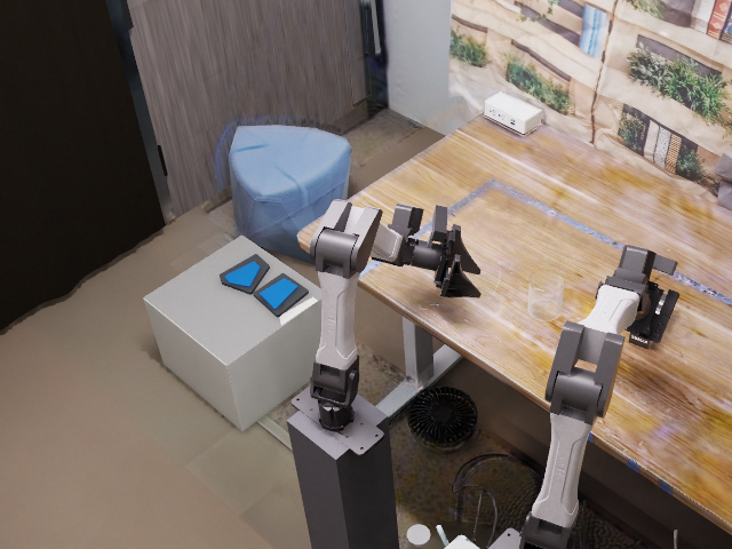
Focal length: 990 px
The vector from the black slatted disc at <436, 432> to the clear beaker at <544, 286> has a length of 0.93 m.
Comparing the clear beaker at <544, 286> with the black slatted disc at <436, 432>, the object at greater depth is the black slatted disc.
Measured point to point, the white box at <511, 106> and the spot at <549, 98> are 0.11 m apart.
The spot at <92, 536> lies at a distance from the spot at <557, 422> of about 1.75 m.
